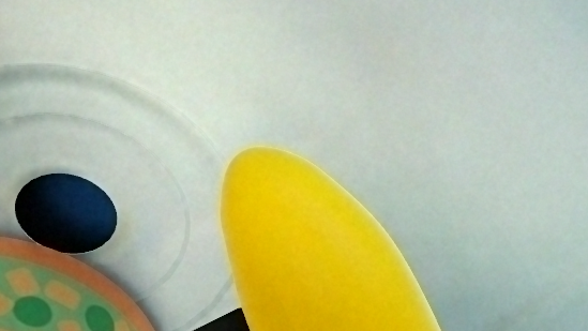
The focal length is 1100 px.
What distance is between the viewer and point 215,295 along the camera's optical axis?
20.7 cm

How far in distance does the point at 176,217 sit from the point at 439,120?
52 mm

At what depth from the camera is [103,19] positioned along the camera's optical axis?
0.177m

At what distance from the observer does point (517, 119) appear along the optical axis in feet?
0.595

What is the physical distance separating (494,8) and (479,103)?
0.017 metres

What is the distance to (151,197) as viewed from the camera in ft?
0.648

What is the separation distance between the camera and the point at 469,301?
203 mm

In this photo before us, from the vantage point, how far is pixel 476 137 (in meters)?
0.184

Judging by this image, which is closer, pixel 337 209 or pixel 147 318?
pixel 337 209

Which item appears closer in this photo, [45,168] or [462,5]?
[462,5]

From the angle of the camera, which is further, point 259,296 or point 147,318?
point 147,318

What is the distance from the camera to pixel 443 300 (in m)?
0.203

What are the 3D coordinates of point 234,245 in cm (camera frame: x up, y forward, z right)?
(-0.8, 11.4, -0.6)

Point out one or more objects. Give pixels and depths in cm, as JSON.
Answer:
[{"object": "yellow banana", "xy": [345, 294], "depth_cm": 11.0}]

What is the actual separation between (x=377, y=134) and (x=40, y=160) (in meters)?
0.059

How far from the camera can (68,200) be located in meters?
0.223

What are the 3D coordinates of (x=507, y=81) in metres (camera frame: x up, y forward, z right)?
(0.014, 0.178, 0.035)
